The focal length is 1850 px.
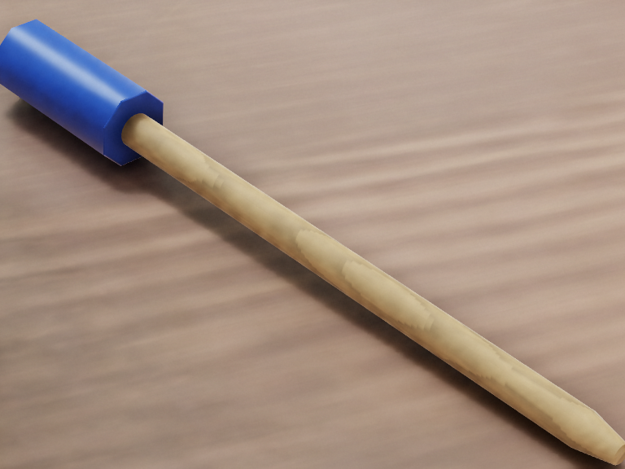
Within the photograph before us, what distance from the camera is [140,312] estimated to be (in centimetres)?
32.2

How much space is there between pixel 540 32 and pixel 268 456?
6.18 inches

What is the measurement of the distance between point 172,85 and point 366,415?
0.112m

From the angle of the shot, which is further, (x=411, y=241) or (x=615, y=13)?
(x=615, y=13)

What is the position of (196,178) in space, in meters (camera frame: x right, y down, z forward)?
(-0.022, -0.010, 0.343)

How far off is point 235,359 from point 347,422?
24 mm

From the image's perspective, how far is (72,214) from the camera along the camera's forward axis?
34.6 centimetres

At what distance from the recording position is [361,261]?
322mm

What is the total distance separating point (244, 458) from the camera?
292 millimetres

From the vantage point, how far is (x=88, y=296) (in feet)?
1.067

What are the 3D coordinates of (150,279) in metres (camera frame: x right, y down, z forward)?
(-0.029, 0.008, 0.330)

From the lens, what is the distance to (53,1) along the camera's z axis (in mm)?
417

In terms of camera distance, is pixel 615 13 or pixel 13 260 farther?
pixel 615 13

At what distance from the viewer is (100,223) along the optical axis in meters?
0.344

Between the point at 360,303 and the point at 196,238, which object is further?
the point at 196,238

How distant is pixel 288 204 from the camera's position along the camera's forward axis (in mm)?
352

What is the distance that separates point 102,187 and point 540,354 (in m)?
0.093
